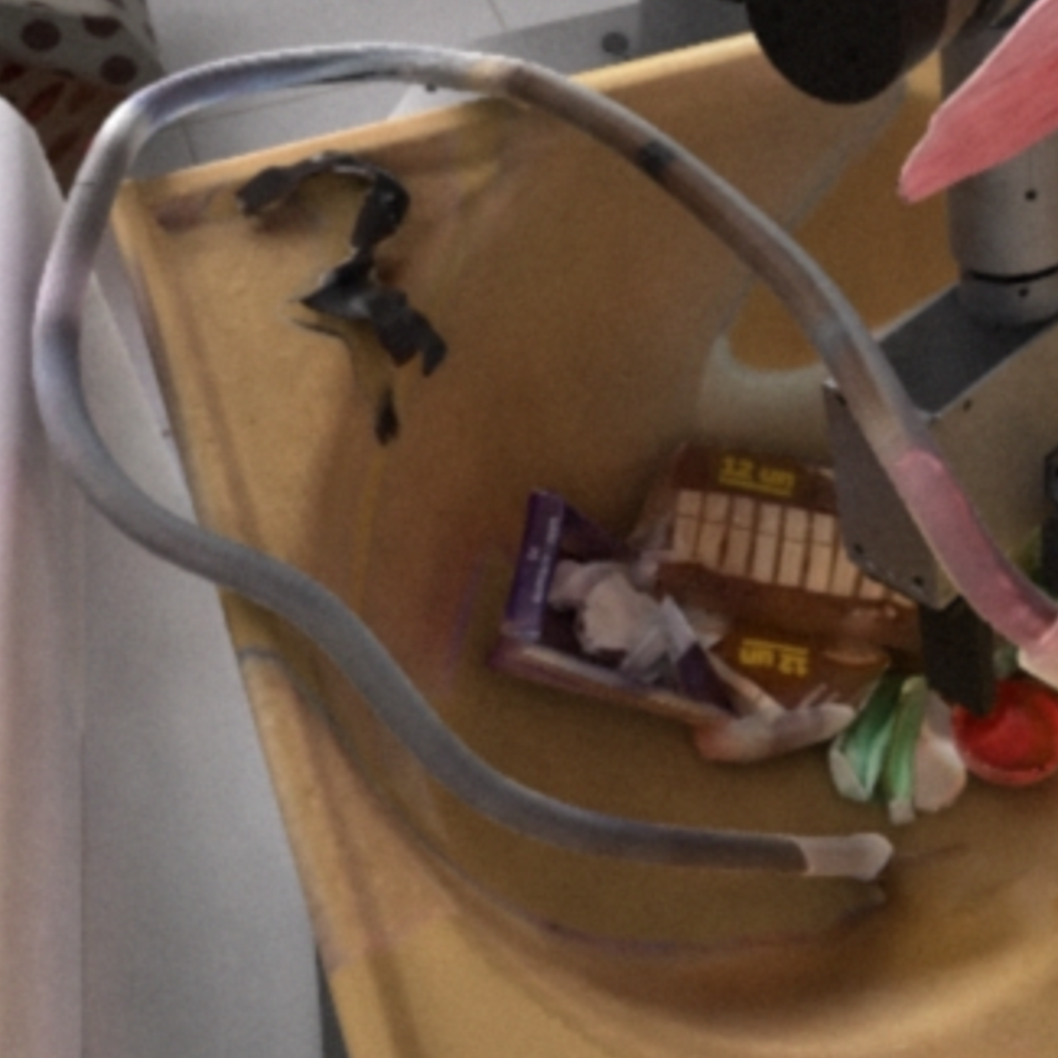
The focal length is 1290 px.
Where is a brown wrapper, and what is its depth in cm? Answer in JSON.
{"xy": [805, 691], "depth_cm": 60.1}
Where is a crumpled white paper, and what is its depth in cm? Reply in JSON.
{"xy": [613, 600], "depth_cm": 60.1}
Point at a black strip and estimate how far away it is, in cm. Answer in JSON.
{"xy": [379, 213], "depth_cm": 50.9}
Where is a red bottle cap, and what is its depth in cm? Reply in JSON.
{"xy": [1010, 737], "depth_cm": 60.1}
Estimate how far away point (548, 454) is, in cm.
62.4
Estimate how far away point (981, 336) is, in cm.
42.1
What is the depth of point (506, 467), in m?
0.608
